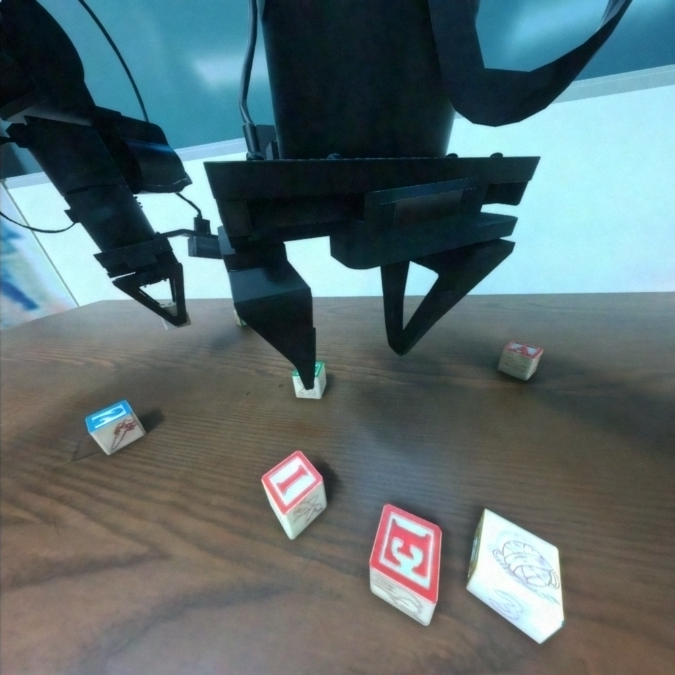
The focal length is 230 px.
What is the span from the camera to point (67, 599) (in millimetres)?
125

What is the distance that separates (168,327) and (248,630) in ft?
0.989

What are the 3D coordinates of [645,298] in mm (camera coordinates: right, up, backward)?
(601, 77, -440)

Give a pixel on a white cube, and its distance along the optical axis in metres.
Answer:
(515, 577), 0.100 metres

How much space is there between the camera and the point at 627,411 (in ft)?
0.683

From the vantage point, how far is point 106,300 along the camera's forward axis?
0.743 meters

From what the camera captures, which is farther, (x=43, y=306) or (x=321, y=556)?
(x=43, y=306)

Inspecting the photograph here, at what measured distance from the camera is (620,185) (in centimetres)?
45.2

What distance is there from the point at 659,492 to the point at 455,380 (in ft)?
0.482

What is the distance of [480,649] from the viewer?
10.1 cm

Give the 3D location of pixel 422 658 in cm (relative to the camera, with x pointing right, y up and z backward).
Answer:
(3.8, -14.2, -10.0)

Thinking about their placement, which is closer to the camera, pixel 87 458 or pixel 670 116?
pixel 87 458

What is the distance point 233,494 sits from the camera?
168 mm

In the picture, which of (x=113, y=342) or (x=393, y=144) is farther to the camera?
(x=113, y=342)

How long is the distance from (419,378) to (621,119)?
630mm

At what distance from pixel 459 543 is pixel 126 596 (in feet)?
0.620

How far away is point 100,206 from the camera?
0.738 ft

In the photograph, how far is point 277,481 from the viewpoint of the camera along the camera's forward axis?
0.145 m
